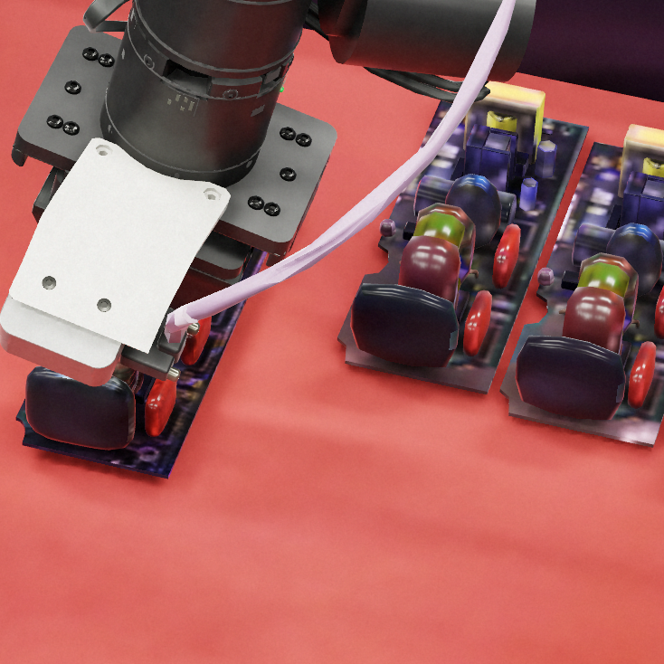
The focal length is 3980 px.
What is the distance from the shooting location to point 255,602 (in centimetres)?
140.9

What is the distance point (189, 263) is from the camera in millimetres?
1353

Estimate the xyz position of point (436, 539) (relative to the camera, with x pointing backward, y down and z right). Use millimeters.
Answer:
(-1437, 75, 38)

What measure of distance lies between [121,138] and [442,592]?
0.200 metres

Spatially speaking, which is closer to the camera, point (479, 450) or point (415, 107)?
point (479, 450)

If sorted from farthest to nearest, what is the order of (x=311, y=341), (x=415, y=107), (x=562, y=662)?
(x=415, y=107) → (x=311, y=341) → (x=562, y=662)

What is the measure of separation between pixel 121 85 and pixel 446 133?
14.5cm

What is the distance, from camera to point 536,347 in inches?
57.54

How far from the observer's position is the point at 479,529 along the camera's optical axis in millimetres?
1442

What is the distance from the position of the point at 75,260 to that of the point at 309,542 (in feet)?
0.501

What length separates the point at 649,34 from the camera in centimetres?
163.8

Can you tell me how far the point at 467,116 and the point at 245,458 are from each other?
0.201 metres

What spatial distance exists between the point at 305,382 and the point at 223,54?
0.682 ft

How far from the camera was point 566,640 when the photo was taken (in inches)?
55.16

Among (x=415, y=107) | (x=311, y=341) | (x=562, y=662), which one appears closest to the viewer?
(x=562, y=662)

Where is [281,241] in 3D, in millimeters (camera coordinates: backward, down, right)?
(-1371, -31, -17)

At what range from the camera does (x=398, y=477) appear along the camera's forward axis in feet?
4.795

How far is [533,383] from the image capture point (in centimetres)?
147.2

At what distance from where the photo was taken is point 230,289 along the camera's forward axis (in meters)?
1.285

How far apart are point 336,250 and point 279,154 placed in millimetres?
165

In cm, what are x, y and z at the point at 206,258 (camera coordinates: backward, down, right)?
(-138.5, -2.6, -4.4)

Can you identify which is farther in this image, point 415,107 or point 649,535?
point 415,107
